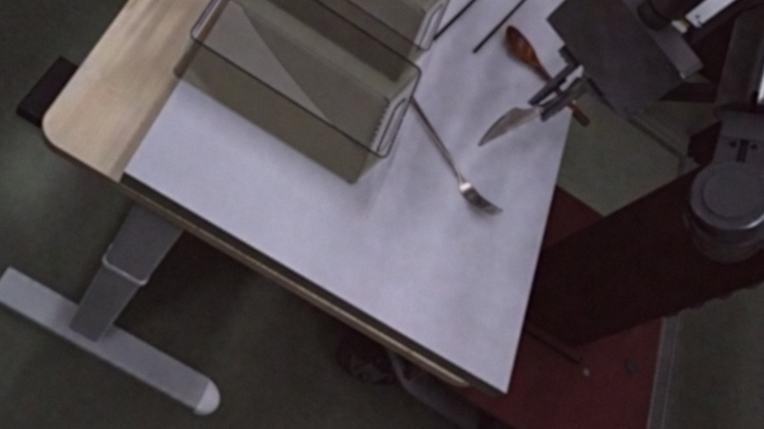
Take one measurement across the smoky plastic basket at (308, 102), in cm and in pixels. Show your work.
Physical size ≈ 17.3 cm
Edges: (264, 132), (338, 13)
Apparent size = √((338 - 264)² + (132 - 13)²) = 140 px
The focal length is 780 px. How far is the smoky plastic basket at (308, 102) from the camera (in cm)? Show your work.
Depth = focal length · physical size / apparent size = 780 · 17.3 / 140 = 96.4 cm
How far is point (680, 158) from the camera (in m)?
2.238
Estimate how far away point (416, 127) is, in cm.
102.3
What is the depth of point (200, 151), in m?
0.874
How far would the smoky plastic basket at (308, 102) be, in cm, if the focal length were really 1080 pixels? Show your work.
Depth = focal length · physical size / apparent size = 1080 · 17.3 / 140 = 133.5 cm
